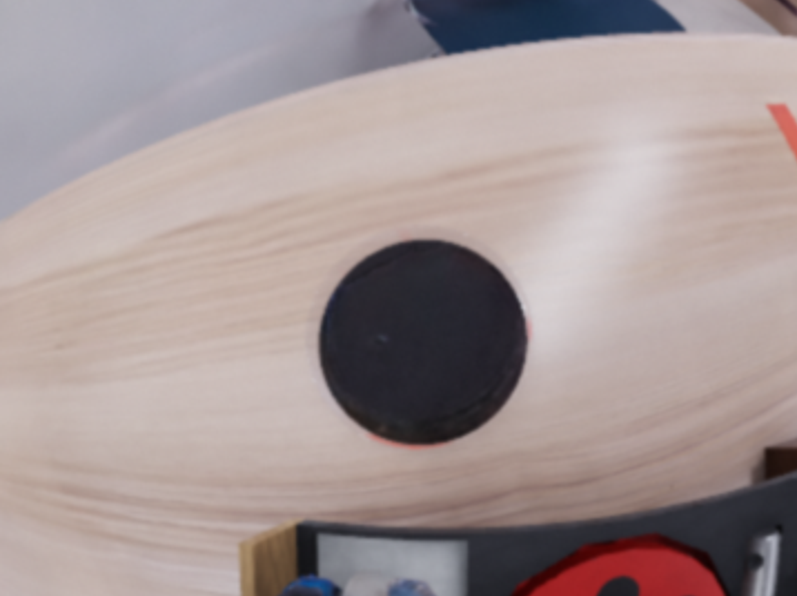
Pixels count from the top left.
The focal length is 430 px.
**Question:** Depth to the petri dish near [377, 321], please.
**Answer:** 17.3 centimetres.

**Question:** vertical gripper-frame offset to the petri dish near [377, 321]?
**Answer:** Up 3.8 centimetres.

